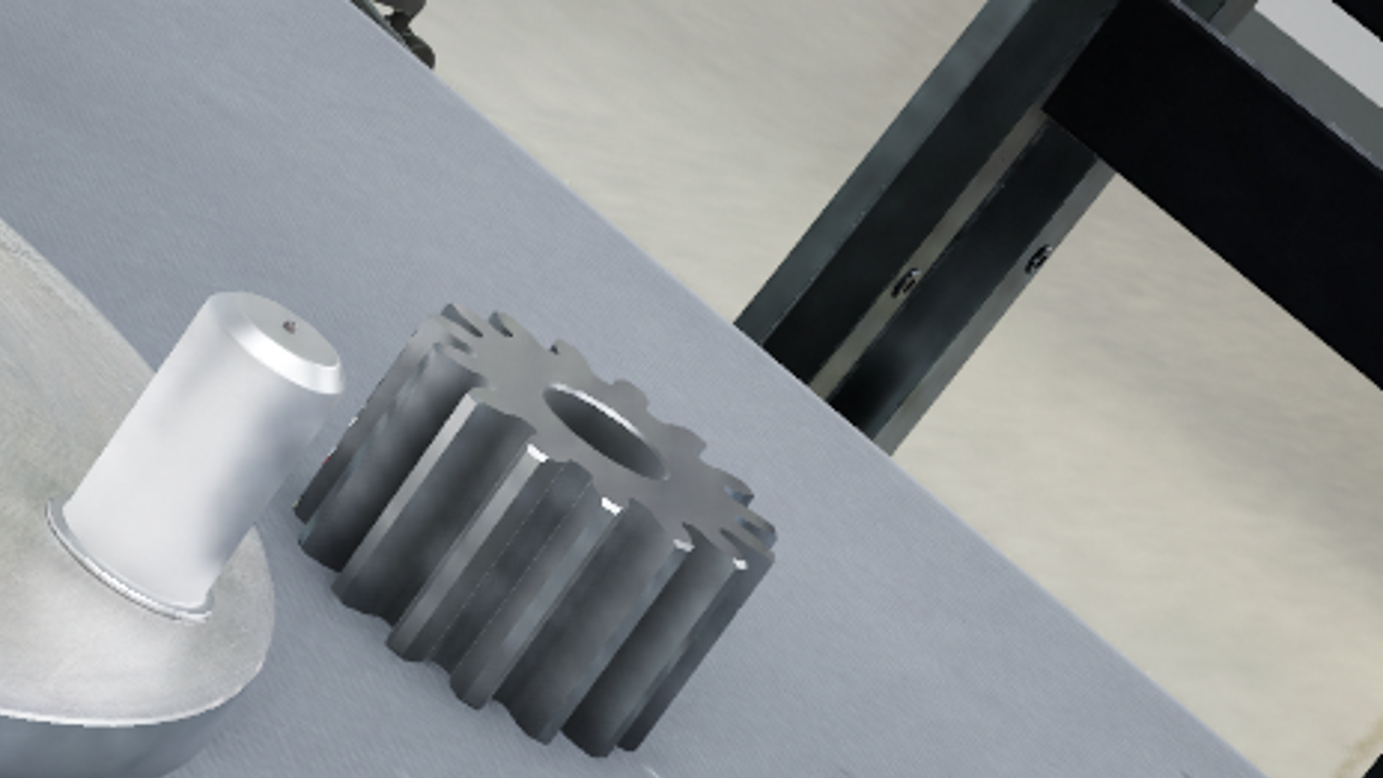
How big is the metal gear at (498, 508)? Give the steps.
True size ~ 4.2 cm
Opposite edges: (360, 411), (705, 653)
Size in the image = sqrt((705 - 360)**2 + (653 - 411)**2) = 421 px
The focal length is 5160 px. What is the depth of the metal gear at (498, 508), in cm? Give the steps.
Distance from the camera = focal length * true size / size in the image = 5160 * 4.2 / 421 = 51.5 cm
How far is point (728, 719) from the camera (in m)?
0.545
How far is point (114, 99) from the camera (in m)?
0.601
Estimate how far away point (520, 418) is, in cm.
49.9
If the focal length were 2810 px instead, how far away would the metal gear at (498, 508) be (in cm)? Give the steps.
Distance from the camera = focal length * true size / size in the image = 2810 * 4.2 / 421 = 28.0 cm
